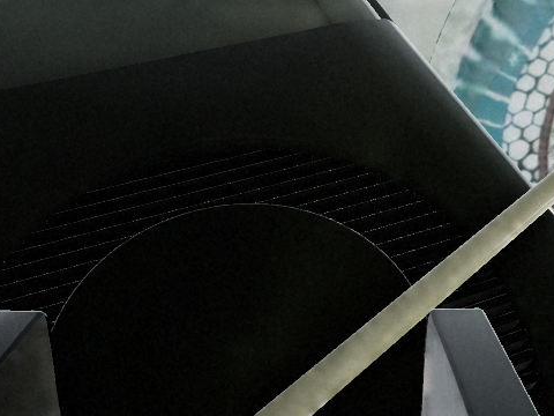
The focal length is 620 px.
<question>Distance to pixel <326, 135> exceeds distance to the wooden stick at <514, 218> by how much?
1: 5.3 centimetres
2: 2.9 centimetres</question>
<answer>2</answer>
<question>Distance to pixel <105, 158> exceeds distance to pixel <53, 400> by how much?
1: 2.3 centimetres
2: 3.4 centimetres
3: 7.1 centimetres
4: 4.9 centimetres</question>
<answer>3</answer>
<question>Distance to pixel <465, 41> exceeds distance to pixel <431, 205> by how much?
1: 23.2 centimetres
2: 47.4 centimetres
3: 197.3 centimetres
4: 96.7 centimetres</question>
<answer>1</answer>
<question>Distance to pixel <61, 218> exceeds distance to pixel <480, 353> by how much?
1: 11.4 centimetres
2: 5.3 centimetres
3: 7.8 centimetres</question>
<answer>3</answer>
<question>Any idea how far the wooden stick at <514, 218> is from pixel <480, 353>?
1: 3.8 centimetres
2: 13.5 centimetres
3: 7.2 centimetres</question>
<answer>3</answer>
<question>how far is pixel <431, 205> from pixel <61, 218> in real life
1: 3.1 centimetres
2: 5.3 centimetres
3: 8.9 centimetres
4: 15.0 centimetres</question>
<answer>3</answer>
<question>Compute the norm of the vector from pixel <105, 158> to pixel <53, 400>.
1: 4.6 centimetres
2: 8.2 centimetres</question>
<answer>2</answer>
